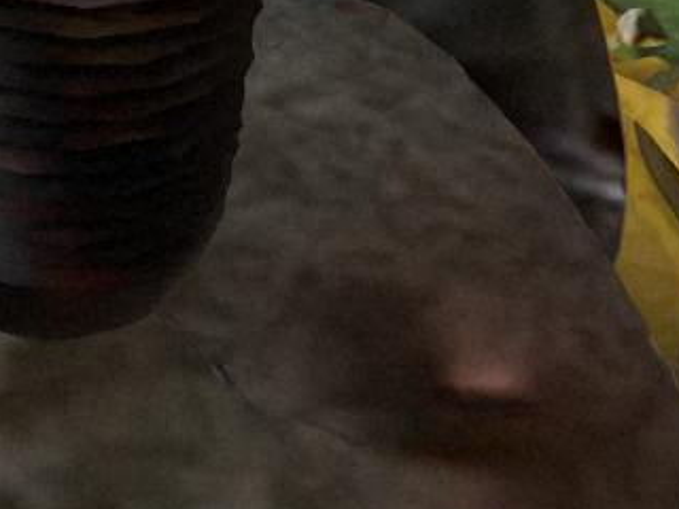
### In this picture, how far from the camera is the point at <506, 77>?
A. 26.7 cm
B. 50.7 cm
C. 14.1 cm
C.

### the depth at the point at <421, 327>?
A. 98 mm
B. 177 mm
A.

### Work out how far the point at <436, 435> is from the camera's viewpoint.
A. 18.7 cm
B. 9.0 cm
B.

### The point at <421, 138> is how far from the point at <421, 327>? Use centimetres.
2.6 cm

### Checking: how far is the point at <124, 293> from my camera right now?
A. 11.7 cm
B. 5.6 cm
B.

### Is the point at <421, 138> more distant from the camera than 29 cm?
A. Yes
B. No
B.

